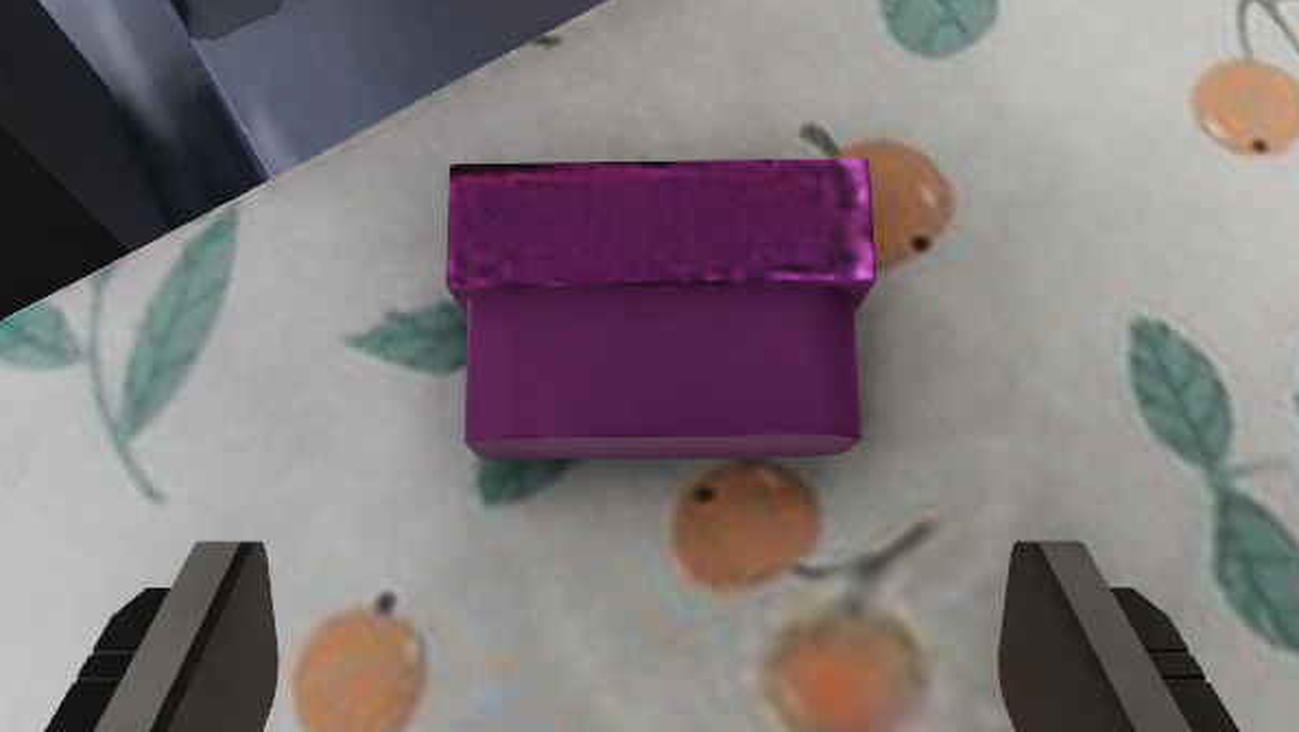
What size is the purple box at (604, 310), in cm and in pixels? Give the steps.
Real size: about 5.9 cm
Edge pixels: (463, 312), (857, 307)
Apparent size = sqrt((857 - 463)^2 + (312 - 307)^2) = 394 px
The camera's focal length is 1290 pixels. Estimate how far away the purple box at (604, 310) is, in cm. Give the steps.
Distance = focal length * real size / apparent size = 1290 * 5.9 / 394 = 19.3 cm
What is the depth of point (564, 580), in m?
0.20
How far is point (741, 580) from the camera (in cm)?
20.3
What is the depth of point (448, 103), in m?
0.24
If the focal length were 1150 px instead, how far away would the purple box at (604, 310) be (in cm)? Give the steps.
Distance = focal length * real size / apparent size = 1150 * 5.9 / 394 = 17.2 cm
